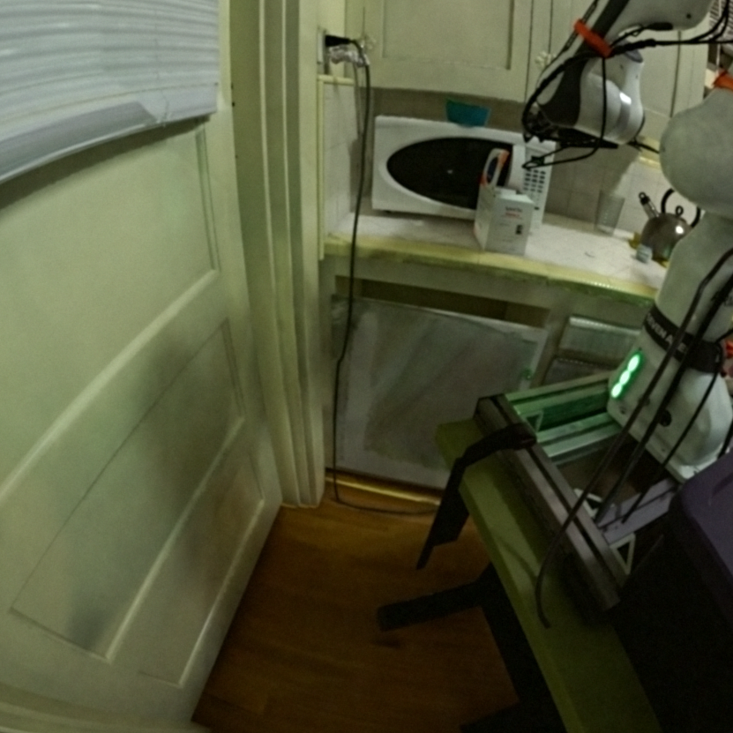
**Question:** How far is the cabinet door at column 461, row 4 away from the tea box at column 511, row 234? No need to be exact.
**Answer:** Roughly 0.58 m.

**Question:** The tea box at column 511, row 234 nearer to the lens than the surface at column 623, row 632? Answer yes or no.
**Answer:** No.

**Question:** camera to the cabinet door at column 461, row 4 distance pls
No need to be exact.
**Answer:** Roughly 0.62 m.

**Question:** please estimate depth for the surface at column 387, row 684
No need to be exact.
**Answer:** Roughly 0.85 m.

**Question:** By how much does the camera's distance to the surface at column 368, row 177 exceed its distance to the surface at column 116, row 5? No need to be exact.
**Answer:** Roughly 0.95 m.

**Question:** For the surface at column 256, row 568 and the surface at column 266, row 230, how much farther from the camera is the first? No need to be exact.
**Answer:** Roughly 0.42 m.

